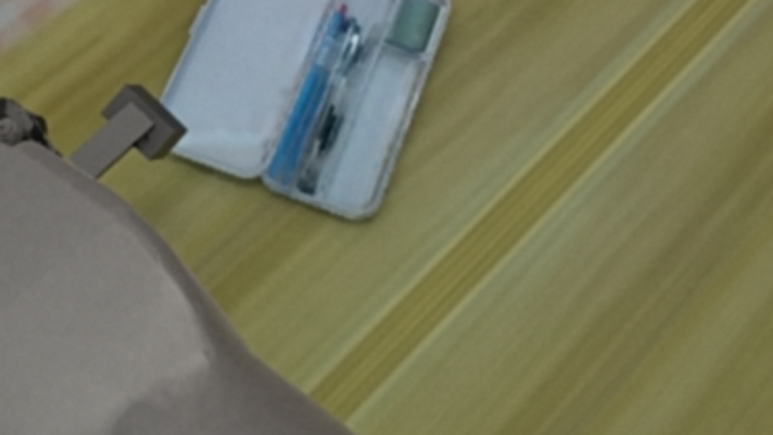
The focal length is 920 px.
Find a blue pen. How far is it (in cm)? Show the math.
Pixel: (307, 92)
Opposite edges: (271, 178), (344, 4)
Size in the image = sqrt((344 - 271)^2 + (178 - 4)^2) = 189 px
True size ≈ 15.2 cm
Depth = focal length * true size / size in the image = 920 * 15.2 / 189 = 74.0 cm
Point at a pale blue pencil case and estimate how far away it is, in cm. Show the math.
Pixel: (233, 110)
Opposite edges: (193, 26), (414, 108)
Size in the image = sqrt((414 - 193)^2 + (108 - 26)^2) = 236 px
True size ≈ 18.5 cm
Depth = focal length * true size / size in the image = 920 * 18.5 / 236 = 72.1 cm
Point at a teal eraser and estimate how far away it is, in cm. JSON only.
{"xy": [425, 19], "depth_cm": 73.5}
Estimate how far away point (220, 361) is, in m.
0.322
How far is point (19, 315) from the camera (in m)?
0.327
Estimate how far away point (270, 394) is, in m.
0.320
